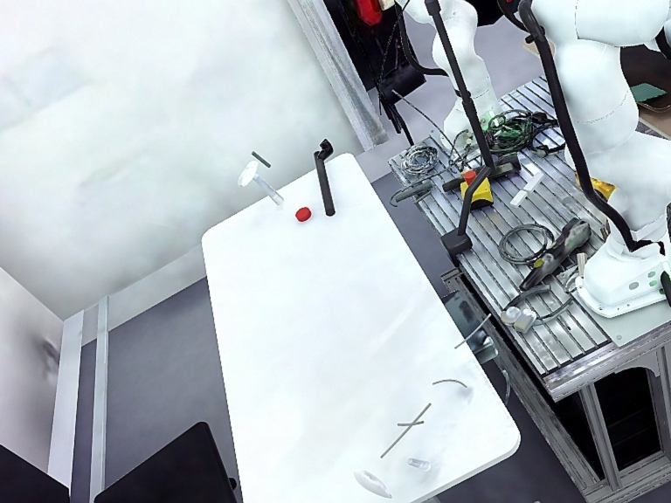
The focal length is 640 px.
Could you check if the green pcb at pixel (647, 93) is closer to the camera than 3.7 meters? yes
Is it the case that point (590, 103) is closer to the camera than point (598, 492)? yes
Quick one: depth of point (267, 83)? 3.34 meters
hey which is further back, point (245, 357) or point (279, 497) point (245, 357)
